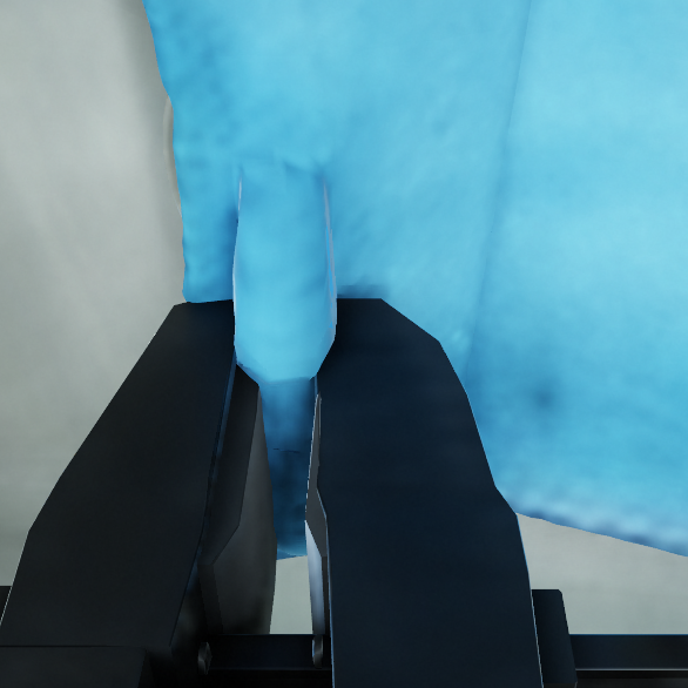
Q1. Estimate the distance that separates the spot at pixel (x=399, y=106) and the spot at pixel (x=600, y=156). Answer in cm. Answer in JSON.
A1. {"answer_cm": 2.4}

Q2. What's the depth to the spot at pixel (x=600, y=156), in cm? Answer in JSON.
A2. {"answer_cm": 10.5}

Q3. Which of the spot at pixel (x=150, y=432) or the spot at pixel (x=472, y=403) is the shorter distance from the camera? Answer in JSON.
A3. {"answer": "spot at pixel (x=150, y=432)"}

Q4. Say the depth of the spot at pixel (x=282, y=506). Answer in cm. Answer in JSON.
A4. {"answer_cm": 10.5}

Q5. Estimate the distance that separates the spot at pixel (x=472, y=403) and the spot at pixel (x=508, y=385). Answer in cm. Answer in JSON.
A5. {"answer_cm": 0.6}

